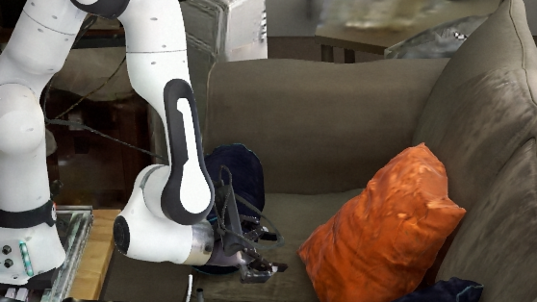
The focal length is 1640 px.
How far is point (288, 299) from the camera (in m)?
3.739
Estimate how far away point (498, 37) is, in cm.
391.6
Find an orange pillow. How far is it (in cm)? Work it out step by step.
Position in the image: (357, 276)
Edge pixels: (320, 301), (447, 182)
Apparent size = sqrt((447 - 320)^2 + (301 - 182)^2) = 174 px
Real size: about 38.6 cm
Distance from the camera = focal length * real size / apparent size = 1640 * 38.6 / 174 = 363.8 cm
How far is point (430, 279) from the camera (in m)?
3.686
